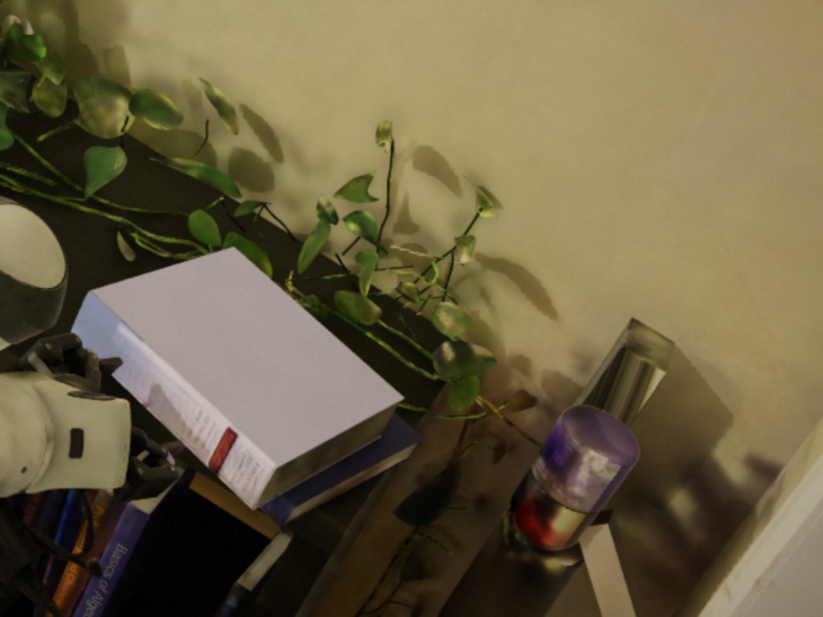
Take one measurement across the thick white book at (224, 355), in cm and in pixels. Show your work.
Actual span ≈ 24.3 cm
Edge pixels: (141, 275), (337, 462)
Span in pixels = √((337 - 141)² + (462 - 275)²) = 271 px
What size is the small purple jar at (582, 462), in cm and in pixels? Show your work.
Actual span ≈ 10.3 cm
Edge pixels: (557, 501), (613, 416)
Span in pixels = √((613 - 557)² + (501 - 416)²) = 102 px
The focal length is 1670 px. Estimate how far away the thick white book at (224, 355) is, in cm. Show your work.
Distance from the camera = focal length · actual span / span in pixels = 1670 · 24.3 / 271 = 149.7 cm
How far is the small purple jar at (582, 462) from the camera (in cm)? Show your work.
Distance from the camera = focal length · actual span / span in pixels = 1670 · 10.3 / 102 = 168.6 cm
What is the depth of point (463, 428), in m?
1.815
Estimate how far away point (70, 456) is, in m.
1.174
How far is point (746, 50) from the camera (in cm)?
160.8
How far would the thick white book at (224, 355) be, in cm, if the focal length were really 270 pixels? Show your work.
Distance from the camera = focal length · actual span / span in pixels = 270 · 24.3 / 271 = 24.2 cm
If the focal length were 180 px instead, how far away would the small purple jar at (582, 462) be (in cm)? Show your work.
Distance from the camera = focal length · actual span / span in pixels = 180 · 10.3 / 102 = 18.2 cm
